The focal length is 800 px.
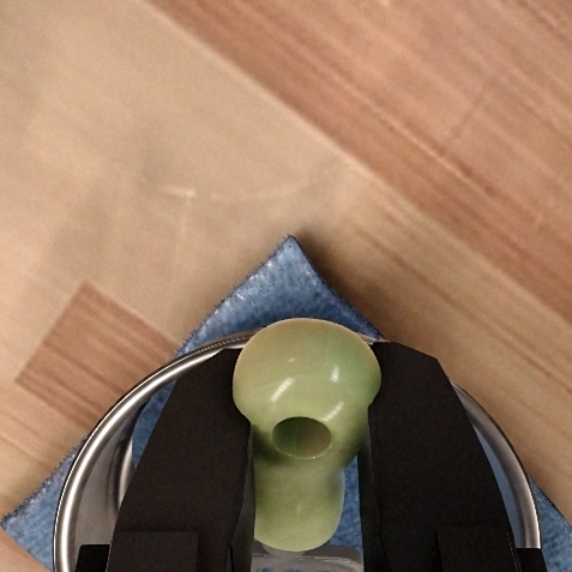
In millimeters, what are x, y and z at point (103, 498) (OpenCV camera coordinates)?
(-42, 49, 183)

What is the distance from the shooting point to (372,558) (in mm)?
115

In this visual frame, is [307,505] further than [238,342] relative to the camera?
No

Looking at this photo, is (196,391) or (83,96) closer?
(196,391)

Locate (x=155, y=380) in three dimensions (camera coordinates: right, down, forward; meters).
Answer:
(-0.025, 0.018, 0.154)

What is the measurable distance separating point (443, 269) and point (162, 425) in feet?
0.300

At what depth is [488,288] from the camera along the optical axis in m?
0.189

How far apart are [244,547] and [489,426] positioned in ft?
0.213

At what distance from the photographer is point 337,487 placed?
0.134 meters

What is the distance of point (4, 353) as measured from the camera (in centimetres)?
18.9

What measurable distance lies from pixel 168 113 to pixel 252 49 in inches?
0.92

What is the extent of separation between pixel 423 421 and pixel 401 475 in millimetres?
10

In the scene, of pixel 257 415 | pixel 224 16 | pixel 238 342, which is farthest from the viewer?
pixel 224 16

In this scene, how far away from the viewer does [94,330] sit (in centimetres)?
18.9

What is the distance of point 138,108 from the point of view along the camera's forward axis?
178 millimetres

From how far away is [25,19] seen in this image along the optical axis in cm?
17.4

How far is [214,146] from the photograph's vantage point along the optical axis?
0.181 metres
